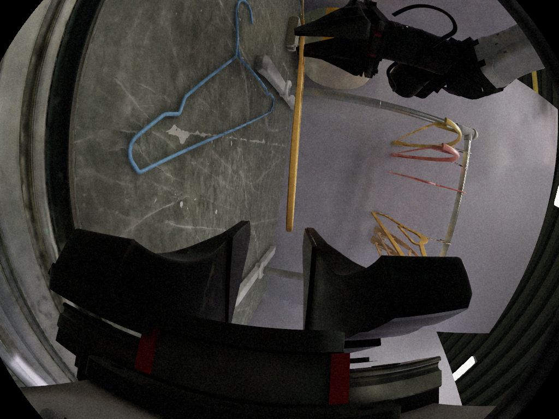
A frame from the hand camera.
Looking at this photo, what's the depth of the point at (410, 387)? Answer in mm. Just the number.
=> 23
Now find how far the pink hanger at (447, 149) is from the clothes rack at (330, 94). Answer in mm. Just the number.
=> 307
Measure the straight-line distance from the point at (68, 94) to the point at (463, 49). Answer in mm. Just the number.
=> 431
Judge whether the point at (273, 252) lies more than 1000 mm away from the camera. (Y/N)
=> N
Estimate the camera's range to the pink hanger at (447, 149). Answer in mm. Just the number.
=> 278
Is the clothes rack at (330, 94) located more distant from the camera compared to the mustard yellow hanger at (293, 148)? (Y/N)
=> Y
